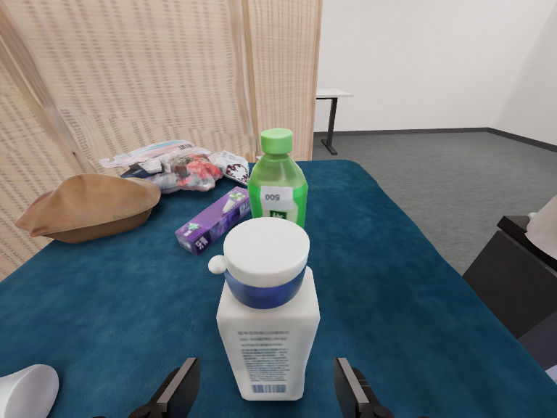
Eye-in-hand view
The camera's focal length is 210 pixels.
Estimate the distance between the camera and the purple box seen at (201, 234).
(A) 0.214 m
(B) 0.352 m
(B) 0.352 m
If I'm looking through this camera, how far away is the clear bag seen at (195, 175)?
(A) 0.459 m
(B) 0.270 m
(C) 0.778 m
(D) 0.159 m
(A) 0.459 m
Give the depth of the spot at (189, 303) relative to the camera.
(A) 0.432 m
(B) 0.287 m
(B) 0.287 m
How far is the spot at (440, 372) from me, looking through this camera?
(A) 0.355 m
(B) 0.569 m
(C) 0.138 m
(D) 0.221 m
(D) 0.221 m
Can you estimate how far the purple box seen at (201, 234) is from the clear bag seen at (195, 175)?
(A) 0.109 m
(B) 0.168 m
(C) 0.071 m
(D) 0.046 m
(B) 0.168 m
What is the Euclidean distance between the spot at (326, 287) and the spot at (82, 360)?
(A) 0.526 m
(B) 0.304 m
(B) 0.304 m
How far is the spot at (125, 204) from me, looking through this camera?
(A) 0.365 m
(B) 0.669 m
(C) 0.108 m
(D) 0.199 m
(A) 0.365 m
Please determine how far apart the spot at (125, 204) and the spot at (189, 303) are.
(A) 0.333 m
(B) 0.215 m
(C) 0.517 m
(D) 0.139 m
(B) 0.215 m
